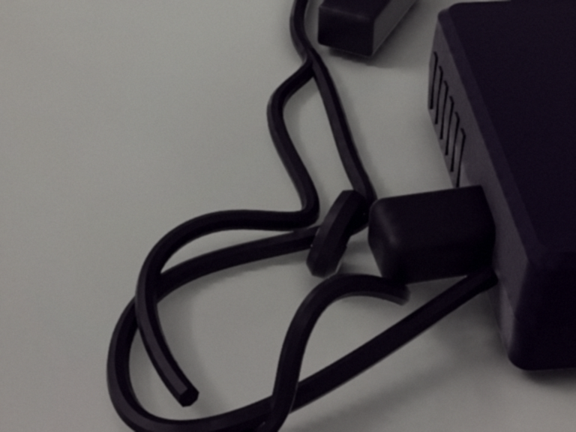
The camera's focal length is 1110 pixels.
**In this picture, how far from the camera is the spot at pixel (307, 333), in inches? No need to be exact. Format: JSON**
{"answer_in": 11}

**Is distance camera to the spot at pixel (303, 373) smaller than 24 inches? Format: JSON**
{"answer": true}

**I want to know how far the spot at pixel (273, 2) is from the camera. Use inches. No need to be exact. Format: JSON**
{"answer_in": 19}

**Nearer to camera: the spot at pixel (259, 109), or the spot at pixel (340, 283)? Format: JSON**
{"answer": "spot at pixel (340, 283)"}

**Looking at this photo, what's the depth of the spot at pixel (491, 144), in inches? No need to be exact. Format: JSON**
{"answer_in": 13}

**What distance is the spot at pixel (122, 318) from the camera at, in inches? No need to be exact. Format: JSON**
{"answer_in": 13}

